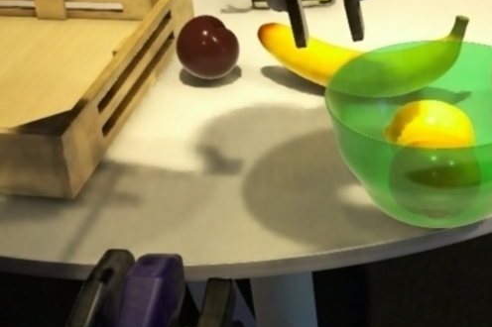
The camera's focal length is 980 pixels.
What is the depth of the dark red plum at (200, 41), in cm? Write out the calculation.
Physical size ~ 5.5 cm
Opposite edges: (184, 25), (230, 71)
Apparent size = sqrt((230 - 184)**2 + (71 - 25)**2) = 65 px
Depth = focal length * physical size / apparent size = 980 * 5.5 / 65 = 82.9 cm
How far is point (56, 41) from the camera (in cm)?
92.7
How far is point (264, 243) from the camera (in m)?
0.652
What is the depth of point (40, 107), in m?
0.817
